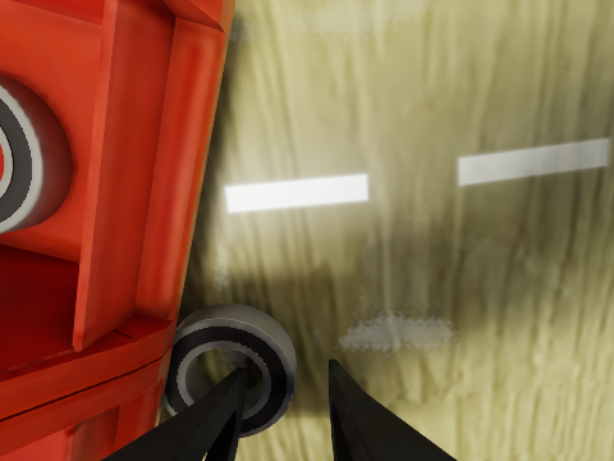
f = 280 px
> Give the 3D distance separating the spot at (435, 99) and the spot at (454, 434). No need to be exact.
About 15 centimeters.
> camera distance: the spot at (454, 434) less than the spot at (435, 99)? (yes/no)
No.
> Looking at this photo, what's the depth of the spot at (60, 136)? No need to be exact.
About 10 centimeters.
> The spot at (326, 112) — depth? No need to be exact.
About 10 centimeters.
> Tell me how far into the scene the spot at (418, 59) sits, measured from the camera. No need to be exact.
About 10 centimeters.
